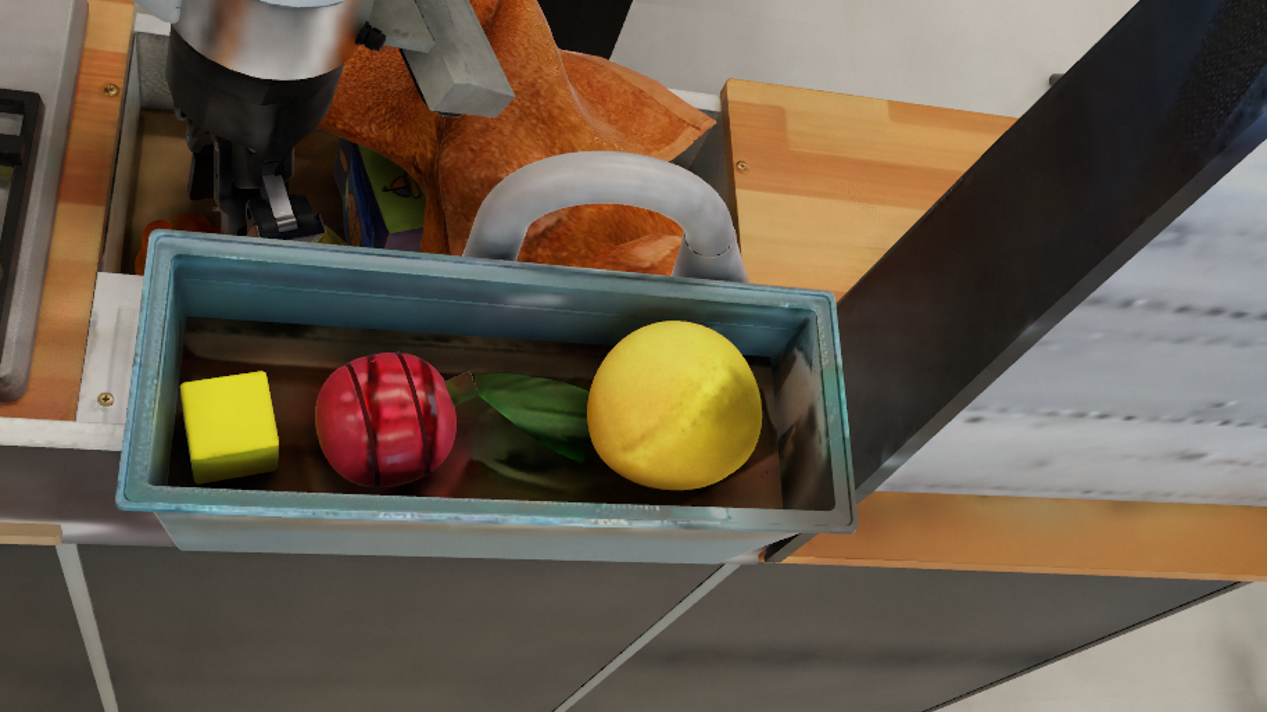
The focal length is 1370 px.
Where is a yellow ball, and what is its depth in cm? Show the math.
Location: (701, 428)
Endpoints: (587, 405), (761, 405)
Size in pixels = 761 − 587 = 174 px
Physical size ≈ 6.5 cm
Distance from the camera = focal length × physical size / size in pixels = 1370 × 6.5 / 174 = 51.2 cm
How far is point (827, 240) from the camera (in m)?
0.78
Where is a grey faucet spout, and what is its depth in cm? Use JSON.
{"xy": [684, 199], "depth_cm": 50.6}
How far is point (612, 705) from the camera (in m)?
1.12
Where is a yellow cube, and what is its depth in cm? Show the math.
Location: (237, 412)
Endpoints: (186, 434), (274, 419)
Size in pixels = √((274 − 186)² + (434 − 419)²) = 89 px
Physical size ≈ 2.9 cm
Distance from the camera = focal length × physical size / size in pixels = 1370 × 2.9 / 89 = 44.6 cm
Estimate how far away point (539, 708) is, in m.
1.11
